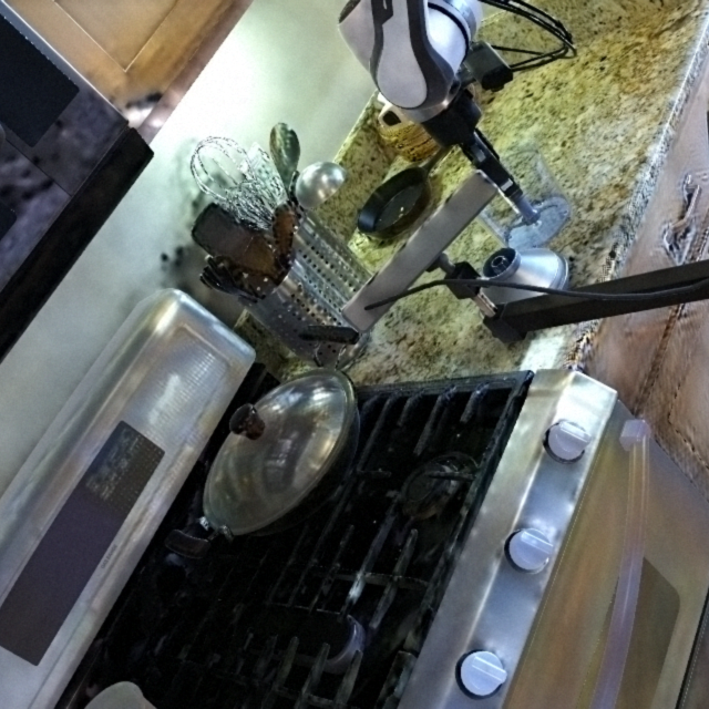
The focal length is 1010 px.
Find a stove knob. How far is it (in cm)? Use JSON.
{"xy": [487, 670], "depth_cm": 100.1}
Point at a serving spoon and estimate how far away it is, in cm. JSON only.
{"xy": [287, 156], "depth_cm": 163.7}
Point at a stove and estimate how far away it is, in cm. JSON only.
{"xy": [463, 522], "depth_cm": 115.2}
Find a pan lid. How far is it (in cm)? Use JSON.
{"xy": [271, 430], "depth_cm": 133.8}
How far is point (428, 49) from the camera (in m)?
1.149
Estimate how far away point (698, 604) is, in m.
1.299
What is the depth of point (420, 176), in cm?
180.2
